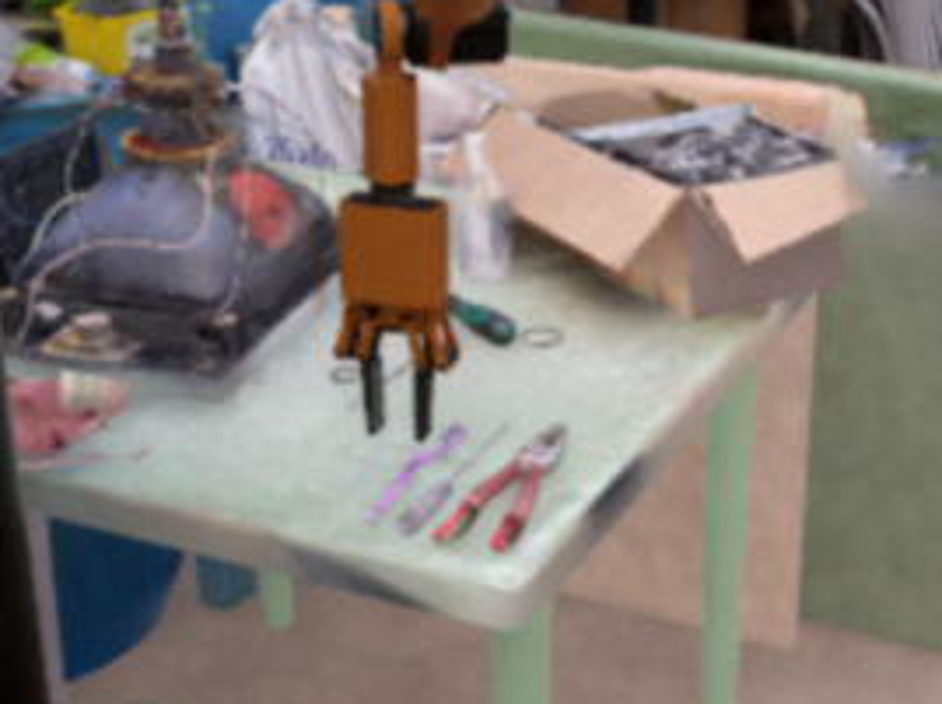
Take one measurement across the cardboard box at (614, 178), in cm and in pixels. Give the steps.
Physical size ≈ 46.9 cm
Edges: (479, 121), (843, 275)
Apparent size = √((843 - 479)² + (275 - 121)²) = 395 px
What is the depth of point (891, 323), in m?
2.21
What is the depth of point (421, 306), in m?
1.28
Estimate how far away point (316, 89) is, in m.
2.20
